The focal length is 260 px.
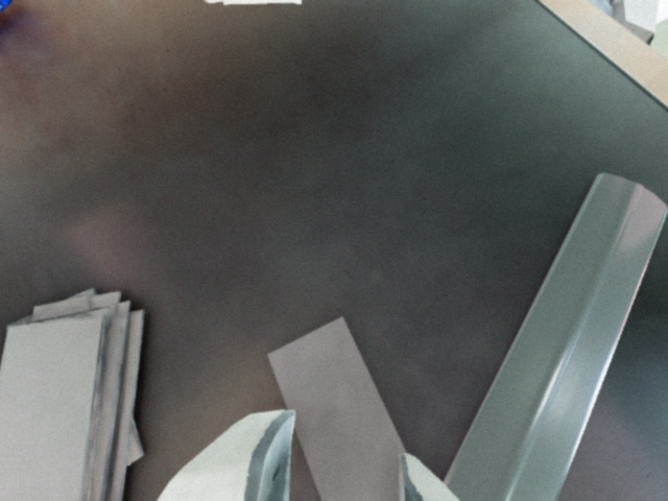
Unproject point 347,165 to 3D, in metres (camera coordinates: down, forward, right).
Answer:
(-0.050, 0.152, 0.009)

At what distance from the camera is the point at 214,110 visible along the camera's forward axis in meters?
0.17

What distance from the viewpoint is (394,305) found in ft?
0.41

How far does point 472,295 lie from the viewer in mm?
127

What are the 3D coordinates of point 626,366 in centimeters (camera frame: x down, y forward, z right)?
(5.4, 11.5, 13.5)

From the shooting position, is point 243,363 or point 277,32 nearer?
point 243,363

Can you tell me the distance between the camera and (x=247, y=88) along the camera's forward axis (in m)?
0.17

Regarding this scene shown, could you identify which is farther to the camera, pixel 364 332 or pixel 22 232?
pixel 22 232

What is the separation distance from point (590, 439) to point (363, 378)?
0.10m

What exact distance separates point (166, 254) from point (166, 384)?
6.3 centimetres

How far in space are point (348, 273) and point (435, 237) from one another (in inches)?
2.02

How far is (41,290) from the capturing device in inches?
5.22

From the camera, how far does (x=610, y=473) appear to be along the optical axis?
0.10 m

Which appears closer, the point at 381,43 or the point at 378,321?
the point at 378,321

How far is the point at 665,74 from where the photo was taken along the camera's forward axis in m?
0.17

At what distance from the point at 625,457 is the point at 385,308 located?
114mm

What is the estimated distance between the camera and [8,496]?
97mm
